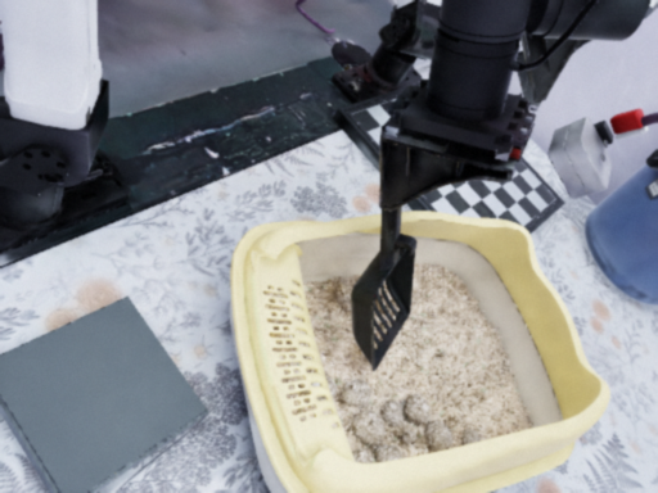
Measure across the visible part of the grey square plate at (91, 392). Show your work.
True size ≈ 12.9 cm
Edge pixels: (49, 332), (137, 464)
Apparent size = √((137 − 49)² + (464 − 332)²) = 159 px
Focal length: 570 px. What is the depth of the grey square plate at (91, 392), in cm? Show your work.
Depth = focal length × true size / apparent size = 570 × 12.9 / 159 = 46.2 cm
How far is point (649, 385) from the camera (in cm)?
84.9
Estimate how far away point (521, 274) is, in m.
0.65
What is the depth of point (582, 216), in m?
1.04
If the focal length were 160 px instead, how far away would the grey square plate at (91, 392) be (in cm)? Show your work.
Depth = focal length × true size / apparent size = 160 × 12.9 / 159 = 13.0 cm
